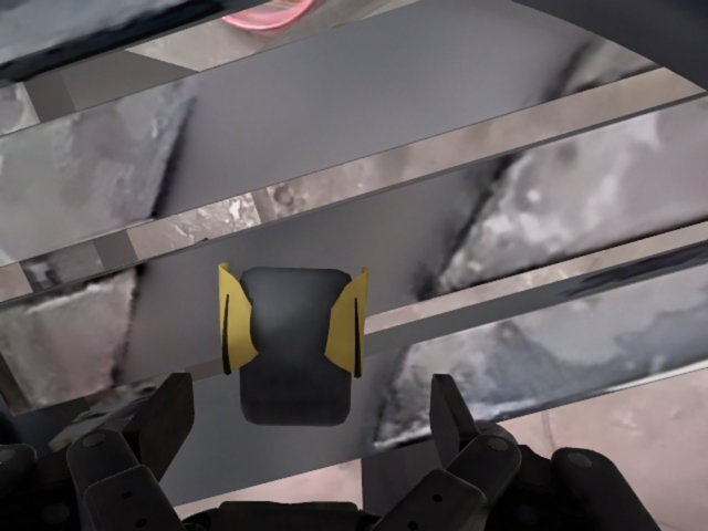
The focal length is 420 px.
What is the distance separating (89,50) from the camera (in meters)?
0.18

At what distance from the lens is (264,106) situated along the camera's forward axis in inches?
6.75

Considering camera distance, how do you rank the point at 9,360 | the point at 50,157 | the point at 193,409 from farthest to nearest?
the point at 9,360 → the point at 50,157 → the point at 193,409

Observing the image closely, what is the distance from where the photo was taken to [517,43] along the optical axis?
0.547ft

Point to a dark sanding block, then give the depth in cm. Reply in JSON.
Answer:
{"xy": [309, 310], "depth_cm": 17.6}

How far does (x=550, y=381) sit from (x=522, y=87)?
135mm

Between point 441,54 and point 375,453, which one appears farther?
point 375,453

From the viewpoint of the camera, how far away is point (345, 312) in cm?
17.1

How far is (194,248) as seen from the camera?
185 mm

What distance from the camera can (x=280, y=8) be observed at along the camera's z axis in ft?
2.92

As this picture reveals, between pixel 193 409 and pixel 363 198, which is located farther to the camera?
pixel 363 198

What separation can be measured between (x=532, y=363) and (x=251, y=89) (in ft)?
0.58

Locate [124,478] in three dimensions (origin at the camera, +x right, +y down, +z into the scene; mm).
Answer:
(-48, 44, 87)

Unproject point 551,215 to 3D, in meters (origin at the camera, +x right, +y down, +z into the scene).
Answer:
(0.087, -0.022, 0.183)

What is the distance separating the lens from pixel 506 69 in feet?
0.55

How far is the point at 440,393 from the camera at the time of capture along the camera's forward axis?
136 millimetres

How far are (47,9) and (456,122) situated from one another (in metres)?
0.17

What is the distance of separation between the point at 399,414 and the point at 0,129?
23.3 centimetres
